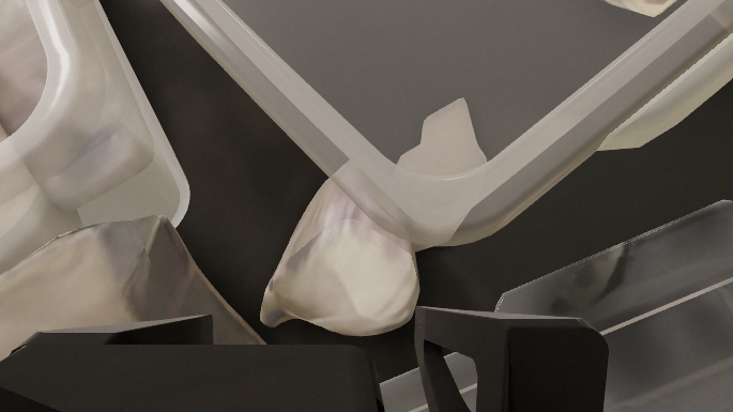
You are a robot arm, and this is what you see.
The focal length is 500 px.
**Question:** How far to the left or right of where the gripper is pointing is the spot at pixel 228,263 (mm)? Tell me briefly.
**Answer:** For the spot at pixel 228,263: 48 millimeters to the left.

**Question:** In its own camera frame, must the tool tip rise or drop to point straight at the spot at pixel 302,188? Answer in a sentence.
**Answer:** That's a move up.

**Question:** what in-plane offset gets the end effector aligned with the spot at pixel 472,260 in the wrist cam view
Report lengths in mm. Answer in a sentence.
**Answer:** Slide 77 millimeters to the right and 1 millimeter up.

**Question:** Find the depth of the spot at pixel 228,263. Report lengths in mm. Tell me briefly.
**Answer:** Maybe 272 millimeters.

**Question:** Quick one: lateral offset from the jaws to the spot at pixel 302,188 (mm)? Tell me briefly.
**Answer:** For the spot at pixel 302,188: 8 millimeters to the left.

